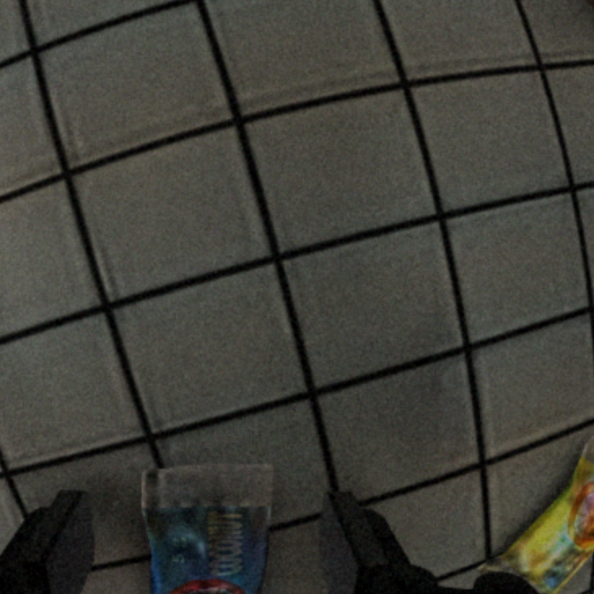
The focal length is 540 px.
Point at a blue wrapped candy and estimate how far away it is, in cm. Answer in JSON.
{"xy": [189, 589], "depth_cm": 15.1}
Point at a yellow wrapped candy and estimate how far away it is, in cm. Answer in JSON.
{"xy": [549, 570], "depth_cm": 15.4}
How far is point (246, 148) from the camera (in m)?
0.13
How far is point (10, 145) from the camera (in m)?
0.13
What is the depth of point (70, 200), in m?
0.13
